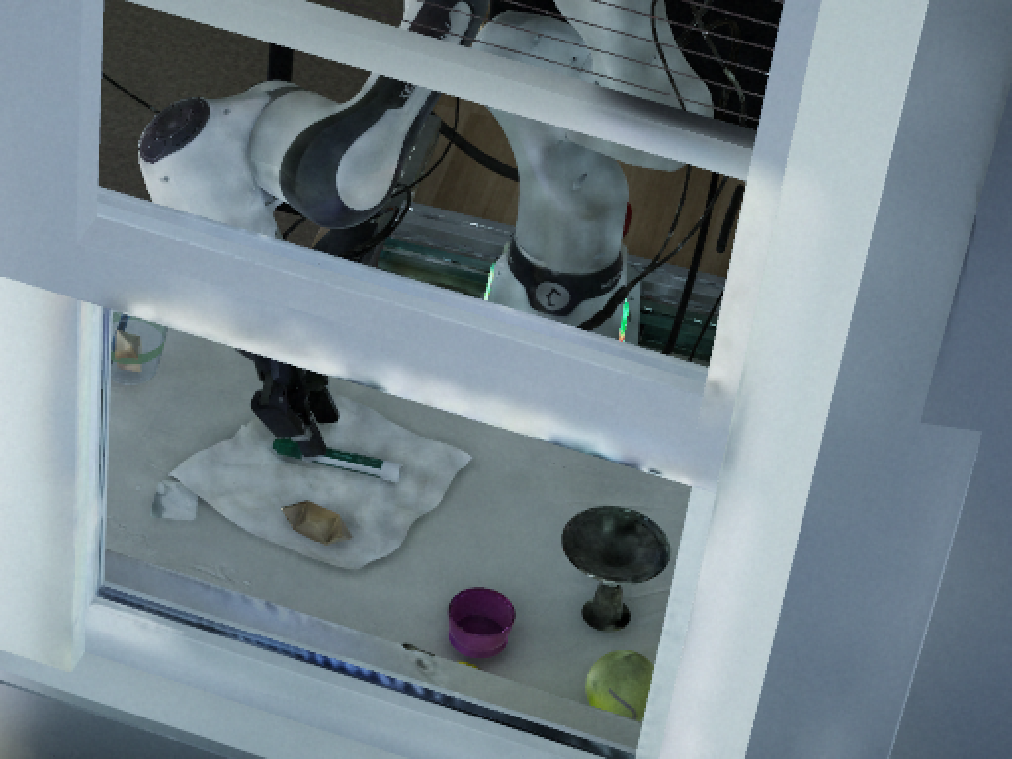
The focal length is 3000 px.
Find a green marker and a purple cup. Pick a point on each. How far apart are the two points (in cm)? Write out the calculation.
Green marker: at (350, 463), depth ~ 274.7 cm
Purple cup: at (489, 631), depth ~ 262.2 cm
Gap across the image ~ 19.2 cm
Depth gap = 274.7 - 262.2 = 12.5 cm
Distance = sqrt(gap across the image**2 + depth gap**2) = sqrt(19.2**2 + 12.5**2) = 22.9 cm
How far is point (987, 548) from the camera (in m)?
2.016
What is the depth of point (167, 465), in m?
2.742
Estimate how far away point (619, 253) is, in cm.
312.4
